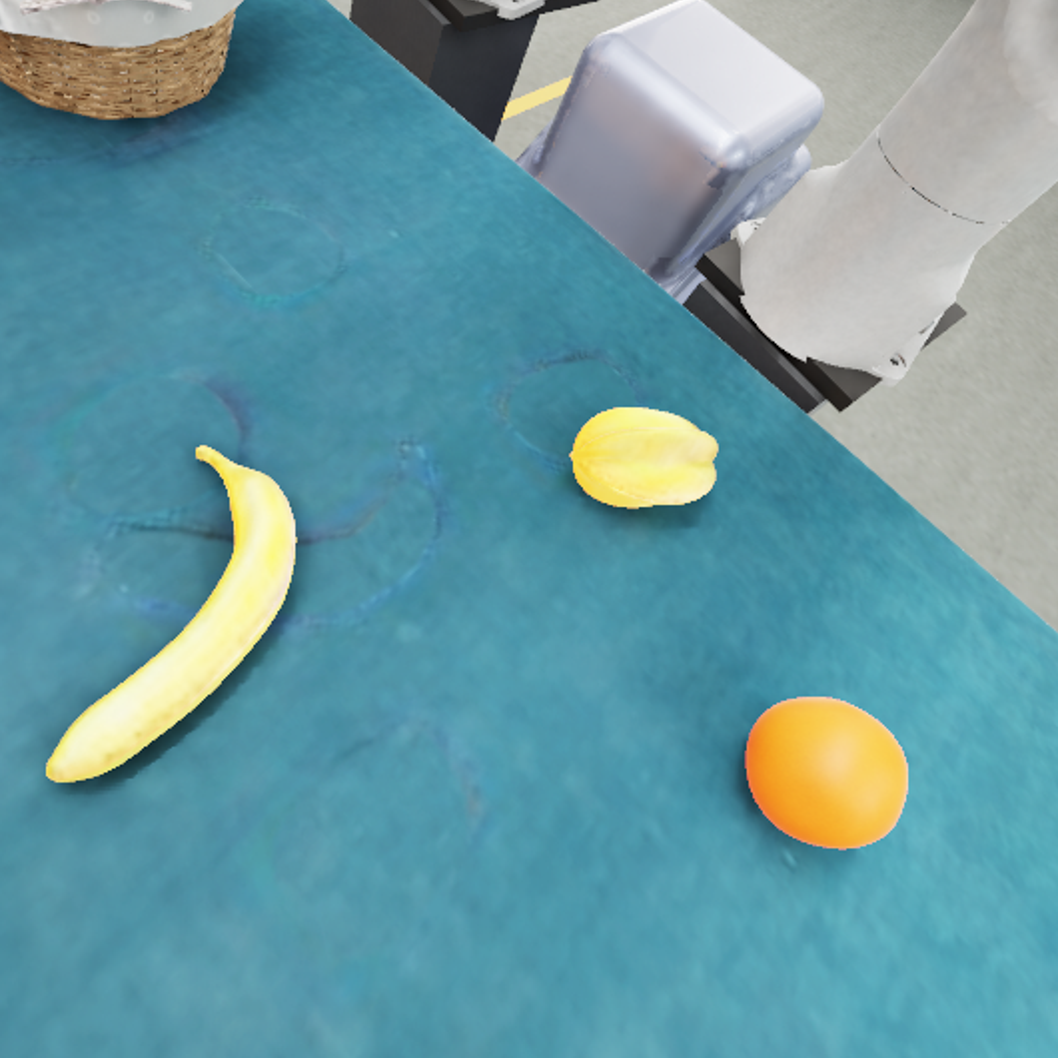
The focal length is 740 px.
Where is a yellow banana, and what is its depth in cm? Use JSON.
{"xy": [246, 609], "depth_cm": 37.1}
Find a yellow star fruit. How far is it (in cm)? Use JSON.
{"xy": [623, 438], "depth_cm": 44.9}
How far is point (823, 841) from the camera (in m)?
0.37
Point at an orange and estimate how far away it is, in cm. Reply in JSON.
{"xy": [811, 783], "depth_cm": 36.8}
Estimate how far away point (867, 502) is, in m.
0.55
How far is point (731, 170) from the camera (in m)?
0.70
